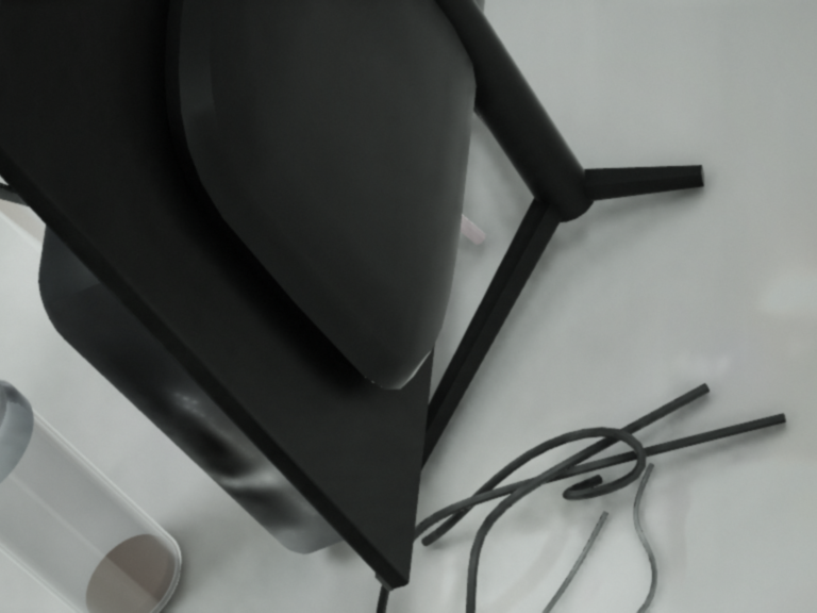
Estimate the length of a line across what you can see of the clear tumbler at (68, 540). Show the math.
Actual size ~ 6.9 cm
Endpoints: (35, 579), (116, 486)
Size in the image = sqrt((116 - 35)**2 + (579 - 486)**2) = 123 px
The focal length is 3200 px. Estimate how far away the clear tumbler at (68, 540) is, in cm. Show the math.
Distance from the camera = focal length * actual size / size in the image = 3200 * 6.9 / 123 = 179.5 cm
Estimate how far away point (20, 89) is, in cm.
136.9
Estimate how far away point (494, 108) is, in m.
1.72
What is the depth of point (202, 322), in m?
1.45
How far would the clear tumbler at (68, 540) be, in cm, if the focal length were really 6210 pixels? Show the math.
Distance from the camera = focal length * actual size / size in the image = 6210 * 6.9 / 123 = 348.4 cm
